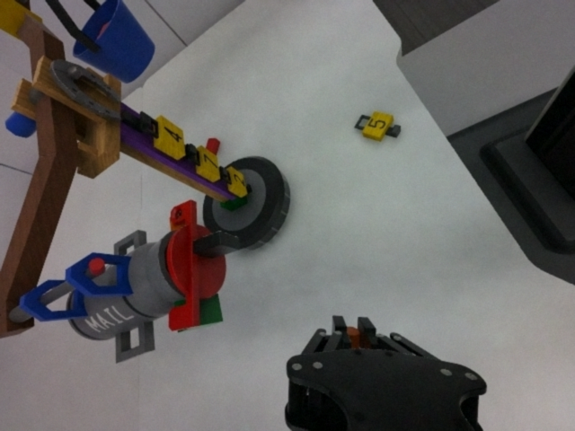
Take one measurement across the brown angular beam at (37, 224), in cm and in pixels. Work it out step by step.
Actual size: about 16.5 cm
Edges: (21, 332), (57, 100)
Apparent size = sqrt((57 - 21)^2 + (332 - 100)^2) = 235 px
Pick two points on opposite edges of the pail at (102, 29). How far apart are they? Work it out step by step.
Actual size: about 8.3 cm
Edges: (72, 52), (129, 10)
Apparent size = sqrt((129 - 72)^2 + (52 - 10)^2) = 71 px
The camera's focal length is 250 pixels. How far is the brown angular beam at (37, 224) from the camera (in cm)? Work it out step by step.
Distance = focal length * actual size / apparent size = 250 * 16.5 / 235 = 17.6 cm
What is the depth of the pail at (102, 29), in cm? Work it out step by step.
Distance = focal length * actual size / apparent size = 250 * 8.3 / 71 = 29.2 cm
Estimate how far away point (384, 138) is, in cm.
34.8
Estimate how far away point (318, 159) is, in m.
0.39
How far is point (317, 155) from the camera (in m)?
0.39
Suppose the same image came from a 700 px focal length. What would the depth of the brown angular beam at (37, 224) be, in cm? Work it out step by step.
Distance = focal length * actual size / apparent size = 700 * 16.5 / 235 = 49.1 cm
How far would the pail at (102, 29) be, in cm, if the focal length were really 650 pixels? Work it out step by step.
Distance = focal length * actual size / apparent size = 650 * 8.3 / 71 = 76.0 cm
